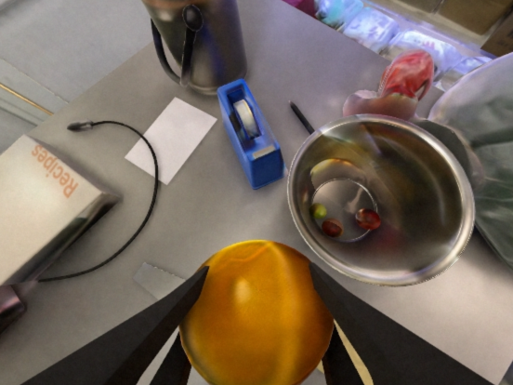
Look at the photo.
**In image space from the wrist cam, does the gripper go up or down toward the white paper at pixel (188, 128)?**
up

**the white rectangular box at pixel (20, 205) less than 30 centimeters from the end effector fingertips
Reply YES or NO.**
NO

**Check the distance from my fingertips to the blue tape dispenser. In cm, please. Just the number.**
18.9

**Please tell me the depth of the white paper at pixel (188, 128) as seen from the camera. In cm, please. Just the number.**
34.0

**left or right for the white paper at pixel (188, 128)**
left

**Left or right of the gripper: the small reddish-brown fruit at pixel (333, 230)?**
right

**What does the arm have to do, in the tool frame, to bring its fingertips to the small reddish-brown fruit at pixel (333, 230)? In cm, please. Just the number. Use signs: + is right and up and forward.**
9.6, -5.2, 12.9

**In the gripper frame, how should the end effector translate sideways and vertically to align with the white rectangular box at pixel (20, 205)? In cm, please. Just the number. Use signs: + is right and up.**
-37.0, -3.3

